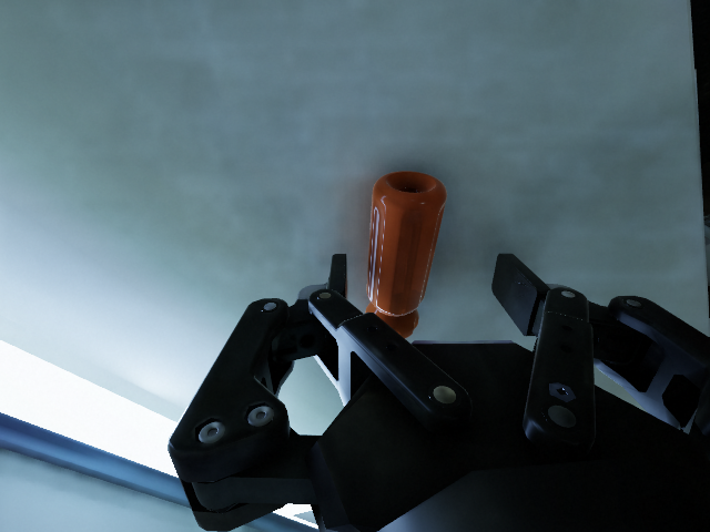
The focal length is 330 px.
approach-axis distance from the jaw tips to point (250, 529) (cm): 0.7
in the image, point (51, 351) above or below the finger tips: below
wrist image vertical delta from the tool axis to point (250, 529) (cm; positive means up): -26.5
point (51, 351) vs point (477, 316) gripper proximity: point (477, 316)
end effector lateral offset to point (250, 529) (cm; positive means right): -12.5
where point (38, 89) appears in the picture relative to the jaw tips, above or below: above
